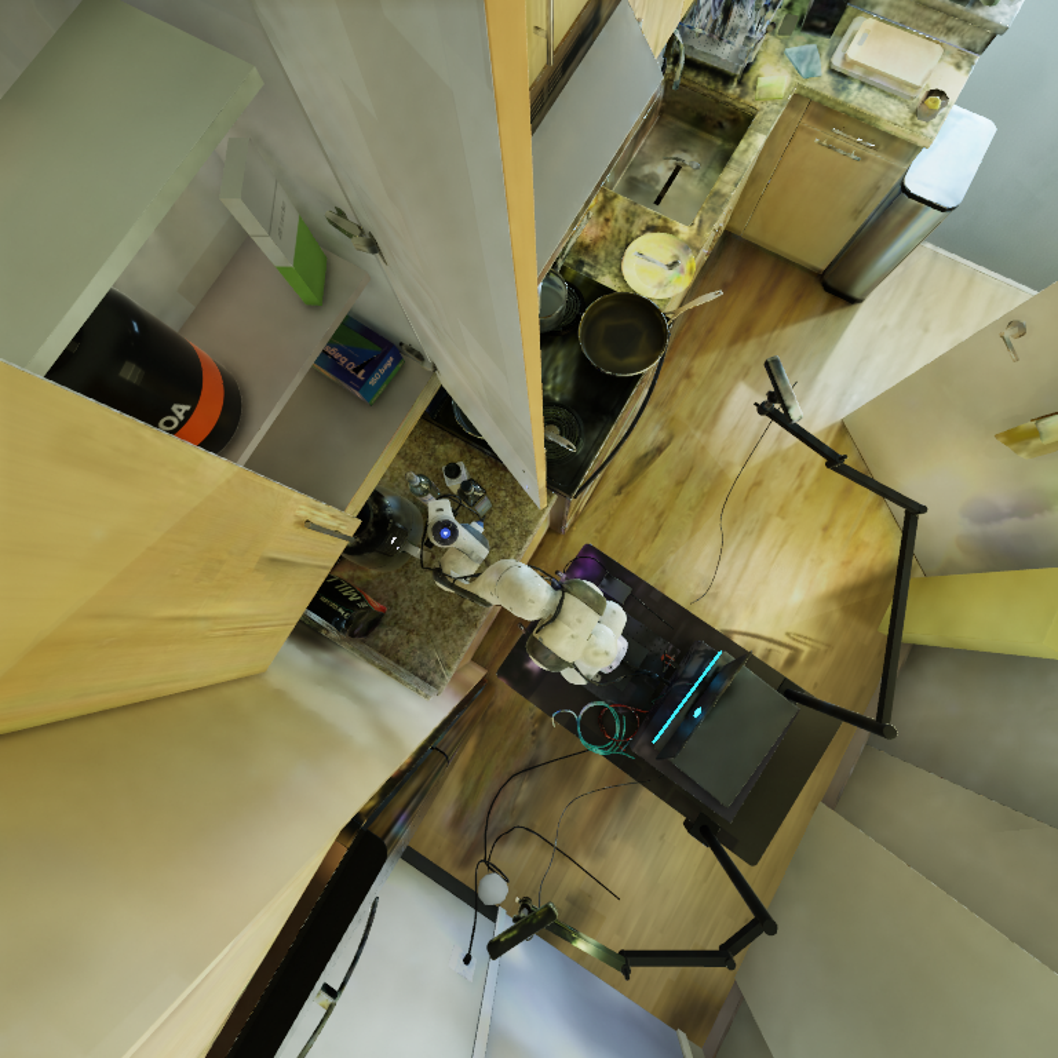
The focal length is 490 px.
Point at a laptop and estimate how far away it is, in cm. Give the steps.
Location: (712, 743)
Opposite edges: (689, 776), (759, 677)
Apparent span = √((759 - 689)² + (776 - 677)²) = 121 px
Physical span ≈ 39.9 cm
Distance from the camera = focal length · physical span / apparent span = 490 · 39.9 / 121 = 161.6 cm
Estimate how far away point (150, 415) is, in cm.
64.3
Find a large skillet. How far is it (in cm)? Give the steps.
Location: (615, 320)
Opposite edges: (650, 300), (651, 367)
Apparent span = √((651 - 650)² + (367 - 300)²) = 67 px
Physical span ≈ 23.9 cm
Distance from the camera = focal length · physical span / apparent span = 490 · 23.9 / 67 = 174.8 cm
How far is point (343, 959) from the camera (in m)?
1.672
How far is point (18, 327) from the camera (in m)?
0.480
